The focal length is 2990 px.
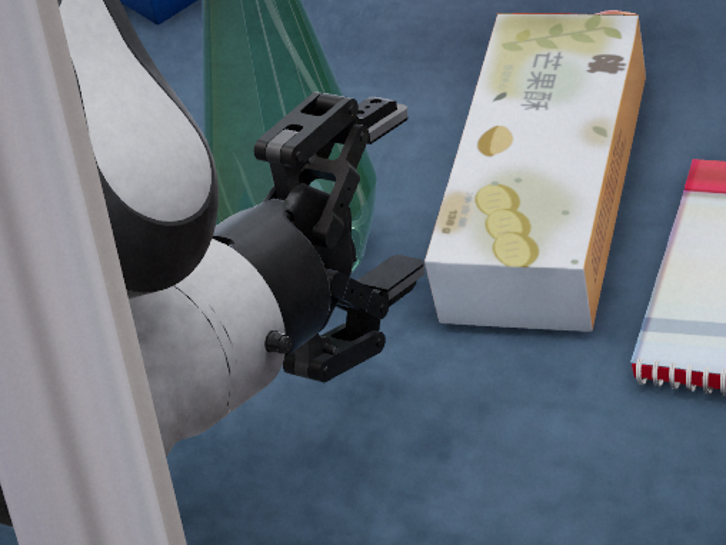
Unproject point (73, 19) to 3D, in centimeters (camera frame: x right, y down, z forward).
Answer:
(-13.0, -11.4, 134.5)

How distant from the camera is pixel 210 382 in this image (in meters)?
1.439

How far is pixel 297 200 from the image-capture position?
1524 mm

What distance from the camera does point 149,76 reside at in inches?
53.50

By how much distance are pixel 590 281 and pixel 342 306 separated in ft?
0.536

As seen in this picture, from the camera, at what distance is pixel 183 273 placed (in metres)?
1.358

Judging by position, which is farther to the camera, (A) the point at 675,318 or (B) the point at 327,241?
(A) the point at 675,318

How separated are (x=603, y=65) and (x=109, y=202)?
0.552 meters

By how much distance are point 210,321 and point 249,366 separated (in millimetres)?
35

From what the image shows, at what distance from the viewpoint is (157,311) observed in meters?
1.433

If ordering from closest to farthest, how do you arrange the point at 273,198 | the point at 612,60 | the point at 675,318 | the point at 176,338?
the point at 176,338 → the point at 273,198 → the point at 675,318 → the point at 612,60

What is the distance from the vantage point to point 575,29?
1.826m

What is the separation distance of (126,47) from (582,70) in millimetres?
498

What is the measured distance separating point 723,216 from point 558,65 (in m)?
0.146

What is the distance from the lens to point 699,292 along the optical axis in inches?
66.60

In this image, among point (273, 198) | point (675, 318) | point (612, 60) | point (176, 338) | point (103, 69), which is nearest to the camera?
point (103, 69)

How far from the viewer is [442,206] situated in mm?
1722

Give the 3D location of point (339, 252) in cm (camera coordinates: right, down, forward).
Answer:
(-1.2, -1.0, 156.1)

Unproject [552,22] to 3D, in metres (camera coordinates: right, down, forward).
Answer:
(0.116, -0.153, 1.835)

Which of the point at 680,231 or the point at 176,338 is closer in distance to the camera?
the point at 176,338

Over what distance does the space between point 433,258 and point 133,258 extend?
1.276 feet

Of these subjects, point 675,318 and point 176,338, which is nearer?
point 176,338

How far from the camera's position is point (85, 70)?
4.382ft
